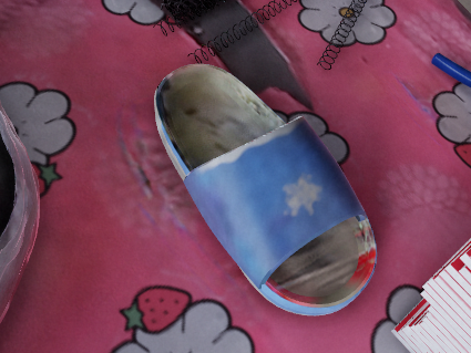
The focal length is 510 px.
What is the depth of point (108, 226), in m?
0.285
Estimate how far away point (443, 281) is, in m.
0.219
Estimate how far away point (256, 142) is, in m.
0.258
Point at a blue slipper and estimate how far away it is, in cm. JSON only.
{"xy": [296, 220], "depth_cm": 26.0}
